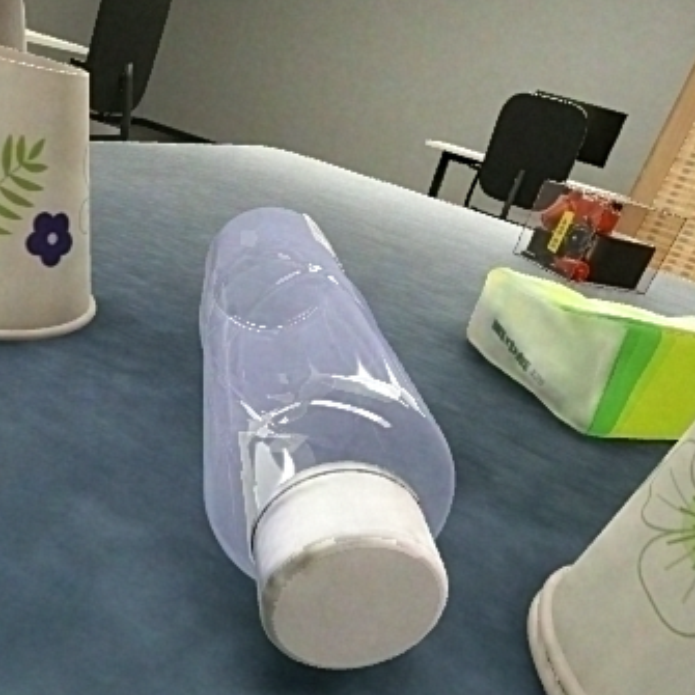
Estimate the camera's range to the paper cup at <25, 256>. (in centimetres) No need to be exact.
19 cm
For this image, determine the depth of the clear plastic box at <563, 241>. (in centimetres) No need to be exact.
61 cm
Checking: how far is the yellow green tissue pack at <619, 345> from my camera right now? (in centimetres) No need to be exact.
25 cm
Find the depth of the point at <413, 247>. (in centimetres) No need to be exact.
54 cm
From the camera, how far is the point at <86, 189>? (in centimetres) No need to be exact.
20 cm
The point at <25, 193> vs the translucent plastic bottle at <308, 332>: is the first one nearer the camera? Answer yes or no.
no
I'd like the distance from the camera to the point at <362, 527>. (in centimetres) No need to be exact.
9 cm
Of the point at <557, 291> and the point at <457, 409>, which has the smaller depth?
the point at <457, 409>
